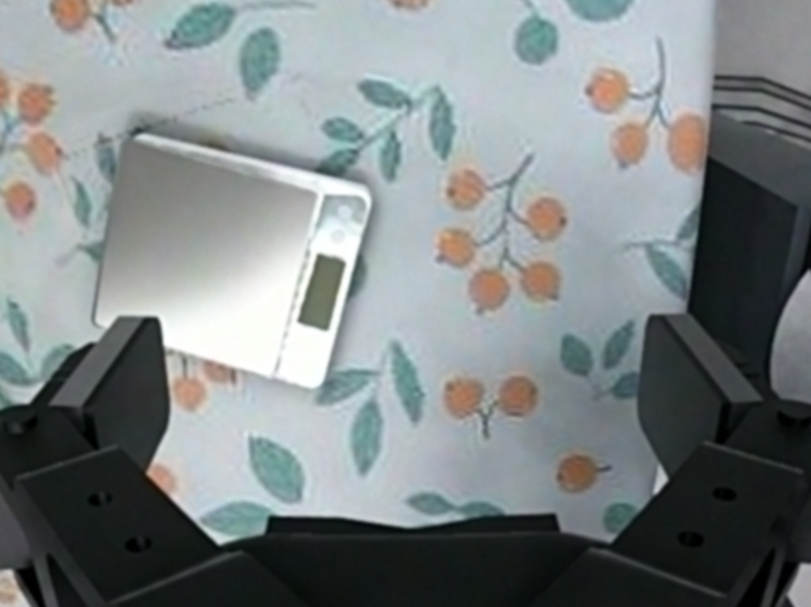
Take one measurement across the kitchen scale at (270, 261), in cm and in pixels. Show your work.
Actual size ≈ 12.1 cm
Edge pixels: (104, 229), (347, 290)
Size in the image = √((347 − 104)² + (290 − 229)²) = 251 px
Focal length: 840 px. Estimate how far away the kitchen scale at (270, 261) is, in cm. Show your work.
Distance from the camera = focal length × actual size / size in the image = 840 × 12.1 / 251 = 40.5 cm
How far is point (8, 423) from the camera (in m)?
0.098
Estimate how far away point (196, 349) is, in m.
0.408
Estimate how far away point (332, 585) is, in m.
0.075
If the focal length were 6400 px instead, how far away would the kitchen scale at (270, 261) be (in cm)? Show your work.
Distance from the camera = focal length × actual size / size in the image = 6400 × 12.1 / 251 = 308.5 cm
